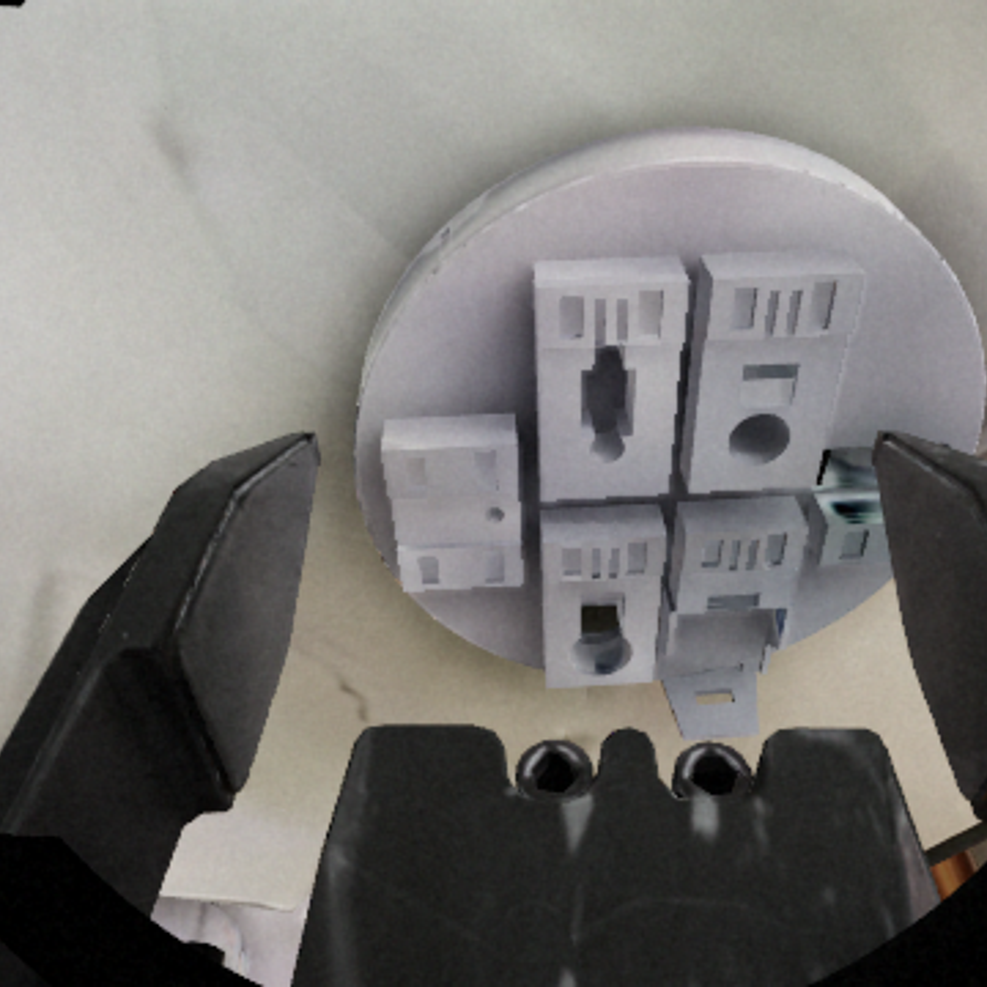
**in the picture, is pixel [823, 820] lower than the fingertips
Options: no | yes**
yes

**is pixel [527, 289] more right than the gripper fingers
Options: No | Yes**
No

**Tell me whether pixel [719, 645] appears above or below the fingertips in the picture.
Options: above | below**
below

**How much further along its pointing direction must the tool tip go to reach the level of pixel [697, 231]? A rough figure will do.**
1 centimeter.

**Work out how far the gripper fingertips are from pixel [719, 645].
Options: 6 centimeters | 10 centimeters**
6 centimeters

